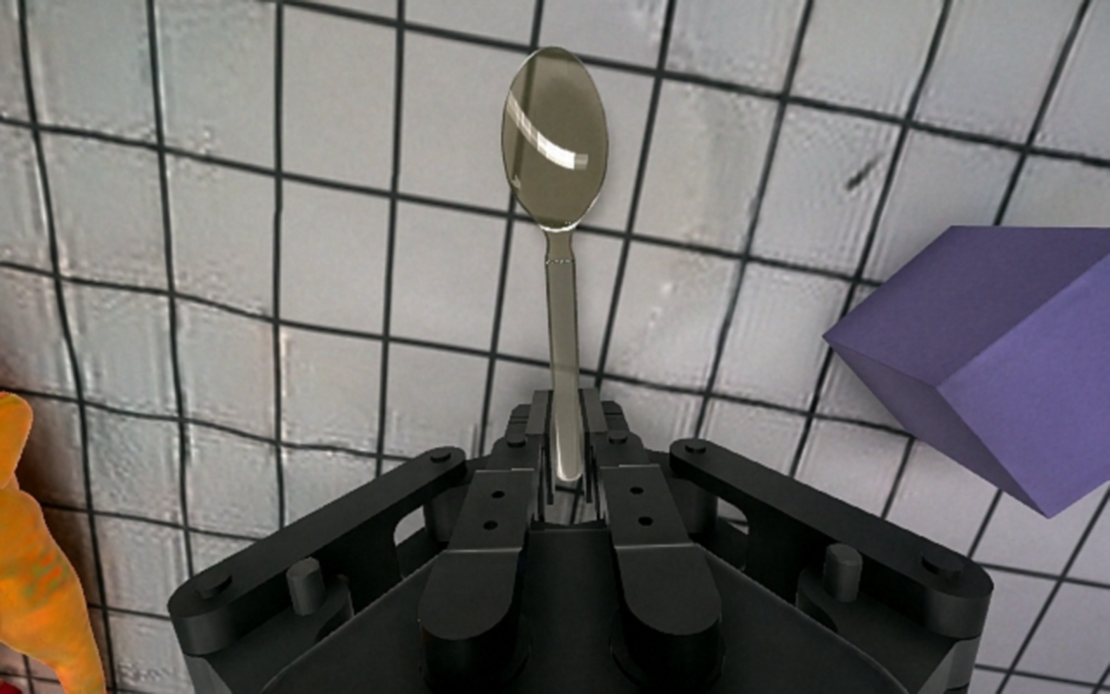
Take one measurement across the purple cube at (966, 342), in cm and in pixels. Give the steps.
Physical size ≈ 7.3 cm
Edge pixels: (966, 225), (966, 468)
Size in the image = 468 − 225 = 243 px
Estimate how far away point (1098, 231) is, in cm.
10.5
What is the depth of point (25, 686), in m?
0.211
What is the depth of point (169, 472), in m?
0.179
